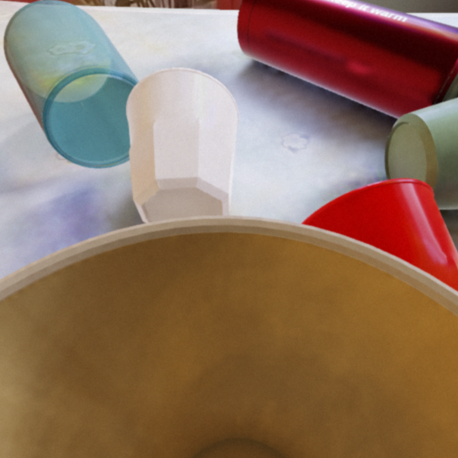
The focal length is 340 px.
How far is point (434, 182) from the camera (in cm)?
16.5
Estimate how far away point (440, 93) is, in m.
0.212
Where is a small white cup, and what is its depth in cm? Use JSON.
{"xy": [197, 176], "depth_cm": 14.9}
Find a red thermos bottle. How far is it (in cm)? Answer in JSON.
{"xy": [325, 25], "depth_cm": 24.0}
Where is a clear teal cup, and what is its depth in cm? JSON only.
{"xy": [64, 65], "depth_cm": 17.6}
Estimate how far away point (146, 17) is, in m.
0.380
